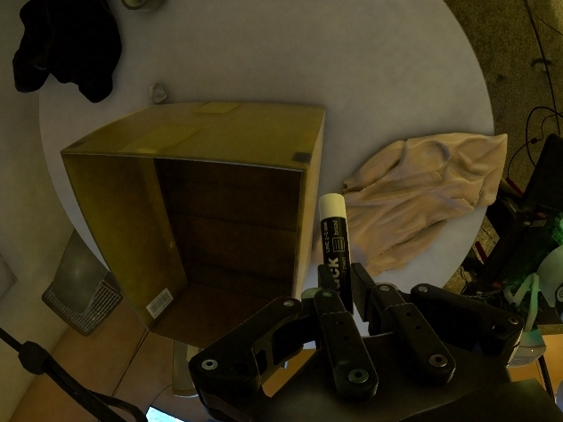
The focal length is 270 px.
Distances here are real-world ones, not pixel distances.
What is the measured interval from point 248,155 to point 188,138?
0.09 m

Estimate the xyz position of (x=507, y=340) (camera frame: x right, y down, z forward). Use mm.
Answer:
(81, 47, 63)

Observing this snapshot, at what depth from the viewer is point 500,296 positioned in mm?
541

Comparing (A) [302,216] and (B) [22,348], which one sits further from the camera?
(A) [302,216]

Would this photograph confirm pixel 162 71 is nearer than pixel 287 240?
Yes

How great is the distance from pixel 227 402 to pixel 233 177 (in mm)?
512

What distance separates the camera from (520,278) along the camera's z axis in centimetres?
50.0

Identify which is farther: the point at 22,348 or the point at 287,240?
the point at 287,240

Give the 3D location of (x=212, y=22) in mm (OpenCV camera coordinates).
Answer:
(-126, -344, 390)

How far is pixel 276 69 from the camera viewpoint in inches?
16.66

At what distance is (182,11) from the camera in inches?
15.02

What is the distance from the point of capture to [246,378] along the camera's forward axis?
0.07 metres

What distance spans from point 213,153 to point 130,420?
1914mm

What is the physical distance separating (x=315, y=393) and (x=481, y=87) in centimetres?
52.3

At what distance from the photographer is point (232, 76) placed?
44.4 centimetres

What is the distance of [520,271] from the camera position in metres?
0.49

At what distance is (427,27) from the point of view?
31.8 cm
